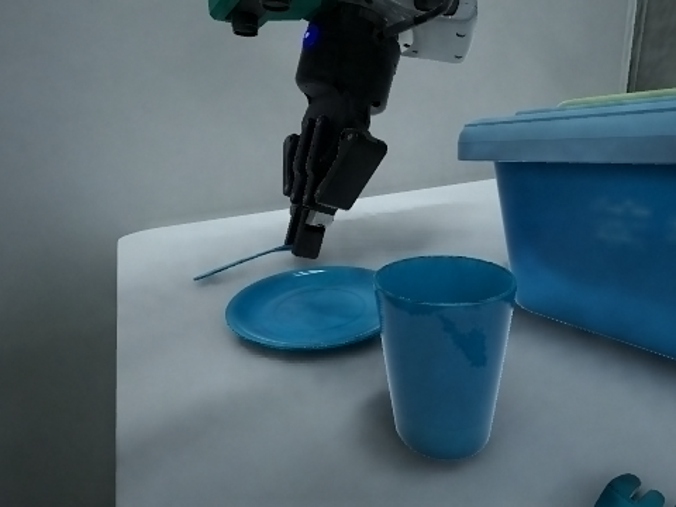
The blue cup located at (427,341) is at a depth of 4 inches.
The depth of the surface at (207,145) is 20 inches.
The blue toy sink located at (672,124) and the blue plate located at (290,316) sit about 7 inches from each other.
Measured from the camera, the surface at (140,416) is 6 inches away.
